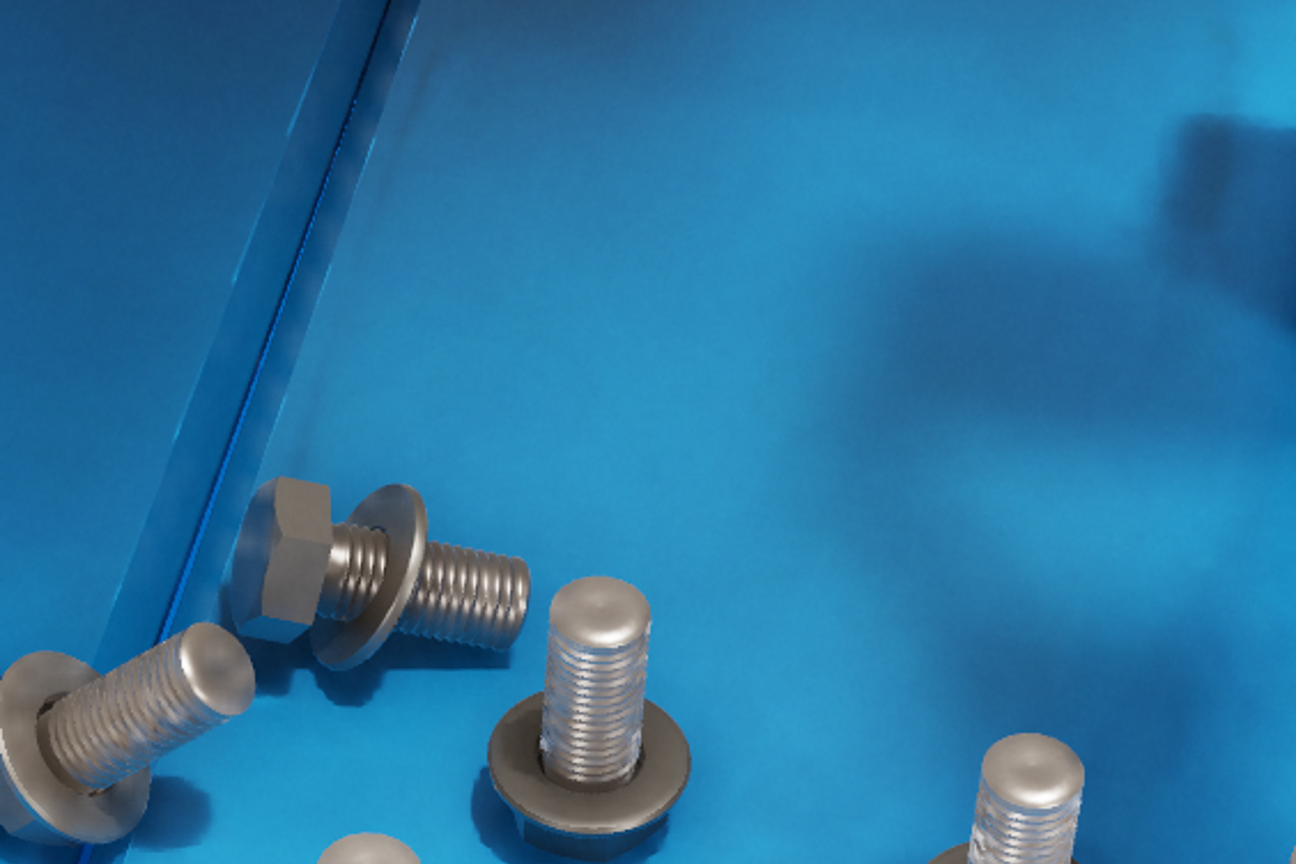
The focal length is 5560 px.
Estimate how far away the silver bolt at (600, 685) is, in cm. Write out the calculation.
Real size ≈ 1.6 cm
Edges: (545, 682), (645, 689)
Size in pixels = √((645 - 545)² + (689 - 682)²) = 100 px
Distance from the camera = focal length · real size / size in pixels = 5560 · 1.6 / 100 = 89.0 cm
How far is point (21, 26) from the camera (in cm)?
103.8
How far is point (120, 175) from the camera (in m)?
1.011
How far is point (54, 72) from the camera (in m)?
1.030
